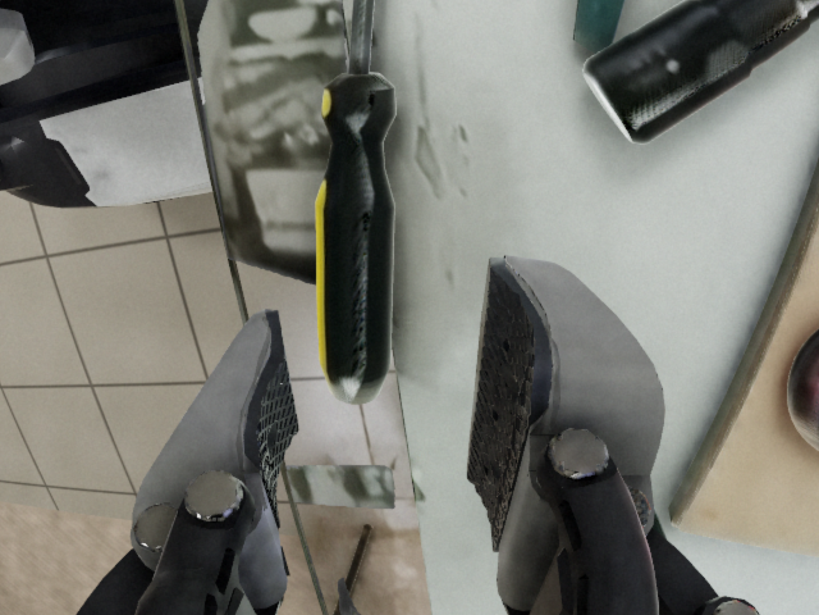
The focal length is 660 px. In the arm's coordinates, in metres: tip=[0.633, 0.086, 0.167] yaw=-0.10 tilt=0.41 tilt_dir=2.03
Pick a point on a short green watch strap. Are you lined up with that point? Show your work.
Short green watch strap: pixel (605, 1)
Going straight down, the gripper lands at: (429, 209)
Offset right in the image ≈ 0.052 m
Offset up in the image ≈ 0.064 m
Image right, in the arm's axes = (cos(yaw), sin(yaw)) = (cos(-0.10), sin(-0.10)) = (0.995, -0.100)
Image up, in the arm's axes = (-sin(yaw), cos(yaw)) = (0.100, 0.995)
Move = offset right × image right + offset up × image up = 0.052 × (0.995, -0.100) + 0.064 × (0.100, 0.995) = (0.058, 0.058) m
Goal = tip + move = (0.633, 0.086) + (0.058, 0.058) = (0.691, 0.144) m
Length of the move = √(0.058² + 0.058²) = 0.082 m
Lined up (within 0.02 m)? 0.082 ≥ 0.02, so no
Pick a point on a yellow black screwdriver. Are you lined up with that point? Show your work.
Yellow black screwdriver: pixel (355, 372)
Going straight down, the gripper lands at: (429, 209)
Offset right in the image ≈ -0.021 m
Offset up in the image ≈ -0.045 m
Image right, in the arm's axes = (cos(yaw), sin(yaw)) = (cos(-0.10), sin(-0.10)) = (0.995, -0.100)
Image up, in the arm's axes = (-sin(yaw), cos(yaw)) = (0.100, 0.995)
Move = offset right × image right + offset up × image up = -0.021 × (0.995, -0.100) + (-0.045) × (0.100, 0.995) = (-0.025, -0.043) m
Goal = tip + move = (0.633, 0.086) + (-0.025, -0.043) = (0.608, 0.043) m
Length of the move = √((-0.025)² + (-0.043)²) = 0.050 m
Lined up (within 0.02 m)? 0.050 ≥ 0.02, so no
